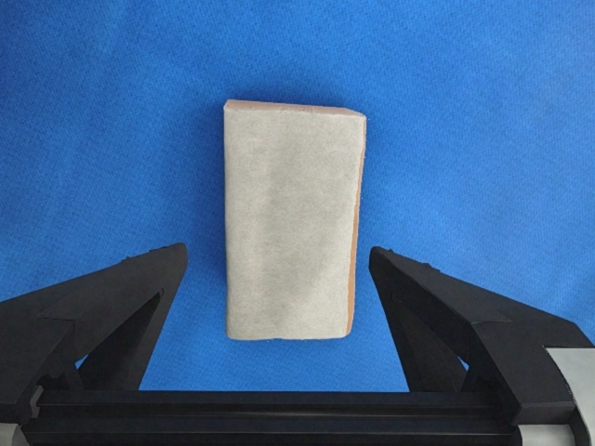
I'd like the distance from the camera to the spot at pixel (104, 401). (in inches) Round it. 3 in
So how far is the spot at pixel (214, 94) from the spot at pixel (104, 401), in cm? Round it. 15 cm
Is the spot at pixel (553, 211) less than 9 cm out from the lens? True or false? false
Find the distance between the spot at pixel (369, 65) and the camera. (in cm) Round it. 20 cm
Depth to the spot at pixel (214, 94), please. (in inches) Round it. 8 in
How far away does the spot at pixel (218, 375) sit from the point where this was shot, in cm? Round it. 25 cm
